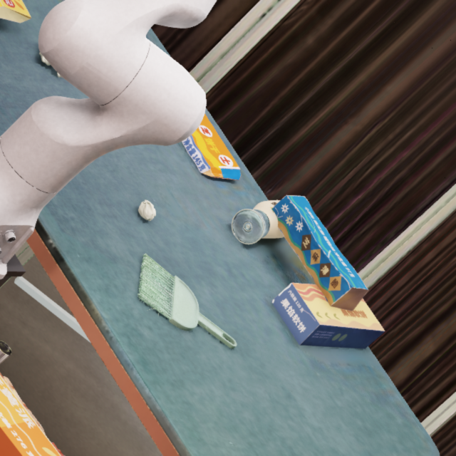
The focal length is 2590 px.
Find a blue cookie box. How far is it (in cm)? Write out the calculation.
Pixel: (315, 249)
Endpoints: (282, 198), (355, 307)
Apparent span = √((355 − 282)² + (307 − 198)²) = 131 px
True span ≈ 21.7 cm
Distance = focal length × true span ÷ apparent span = 2590 × 21.7 ÷ 131 = 429.0 cm
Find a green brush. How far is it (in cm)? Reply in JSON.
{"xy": [160, 292], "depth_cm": 389.2}
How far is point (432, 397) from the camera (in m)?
4.577
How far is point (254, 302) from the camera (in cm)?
411.7
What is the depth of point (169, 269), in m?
3.981
